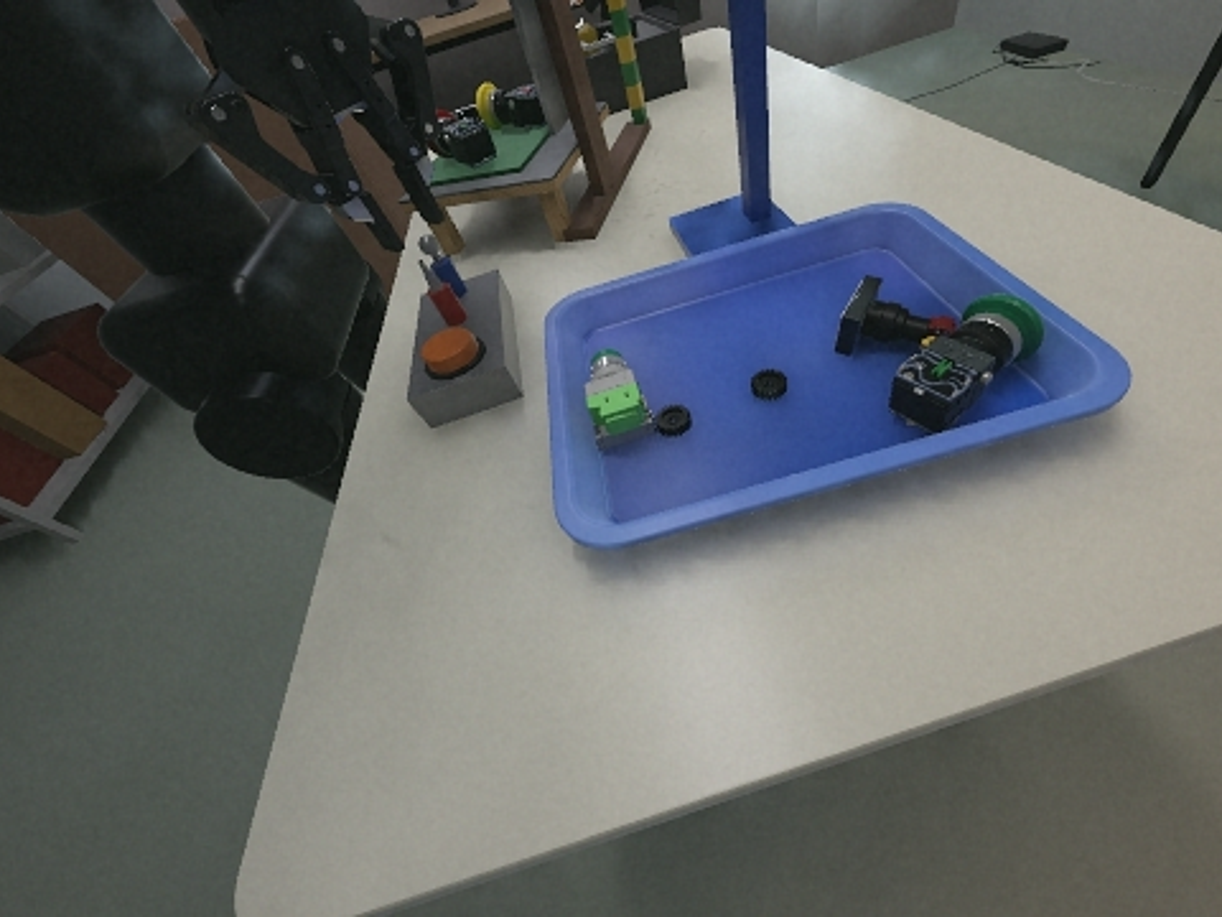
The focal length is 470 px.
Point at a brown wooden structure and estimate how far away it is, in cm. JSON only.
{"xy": [566, 39], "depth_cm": 41.7}
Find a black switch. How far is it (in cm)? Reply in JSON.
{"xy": [874, 319], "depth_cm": 28.4}
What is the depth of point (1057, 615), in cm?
18.8
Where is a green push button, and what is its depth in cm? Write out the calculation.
Position in the image: (948, 365)
Edge pixels: (941, 336), (984, 386)
Apparent size = sqrt((984 - 941)**2 + (386 - 336)**2) = 66 px
True size ~ 3.3 cm
Depth = focal length * true size / apparent size = 470 * 3.3 / 66 = 23.5 cm
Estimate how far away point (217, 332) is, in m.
0.447
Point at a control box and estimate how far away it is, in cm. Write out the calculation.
Position in the image: (479, 357)
Edge pixels: (410, 367), (516, 331)
Apparent size = sqrt((516 - 410)**2 + (367 - 331)**2) = 112 px
True size ~ 8.1 cm
Depth = focal length * true size / apparent size = 470 * 8.1 / 112 = 34.0 cm
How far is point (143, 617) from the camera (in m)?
1.240
